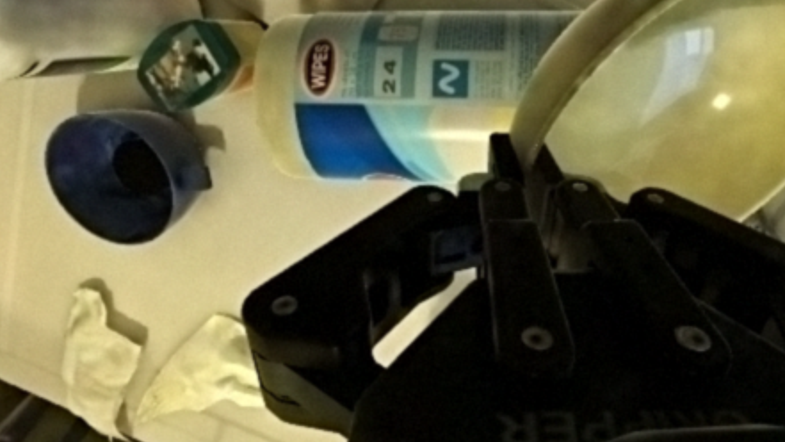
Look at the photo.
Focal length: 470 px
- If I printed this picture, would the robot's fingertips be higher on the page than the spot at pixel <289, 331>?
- yes
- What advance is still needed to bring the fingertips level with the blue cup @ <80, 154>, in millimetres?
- approx. 209 mm
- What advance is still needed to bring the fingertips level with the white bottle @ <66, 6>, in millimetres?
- approx. 122 mm
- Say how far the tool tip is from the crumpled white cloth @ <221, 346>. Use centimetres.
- approx. 39.2 cm
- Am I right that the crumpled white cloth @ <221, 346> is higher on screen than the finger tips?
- no
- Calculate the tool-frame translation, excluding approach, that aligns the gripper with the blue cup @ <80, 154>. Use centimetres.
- 31.9 cm left, then 9.3 cm down
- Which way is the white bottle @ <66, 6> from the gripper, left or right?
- left
